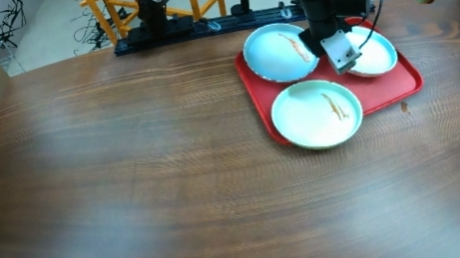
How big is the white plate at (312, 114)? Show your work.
Physical span ≈ 18.4 cm
Edges: (272, 115), (362, 115)
Span in the image = 362 - 272 = 90 px
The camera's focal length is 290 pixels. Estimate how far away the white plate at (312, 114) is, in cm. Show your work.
Depth = focal length × physical span / span in the image = 290 × 18.4 / 90 = 59.3 cm
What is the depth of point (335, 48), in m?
0.55
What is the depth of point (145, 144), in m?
0.61
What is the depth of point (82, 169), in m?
0.58
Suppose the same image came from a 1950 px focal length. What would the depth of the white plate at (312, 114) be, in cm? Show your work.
Depth = focal length × physical span / span in the image = 1950 × 18.4 / 90 = 398.7 cm
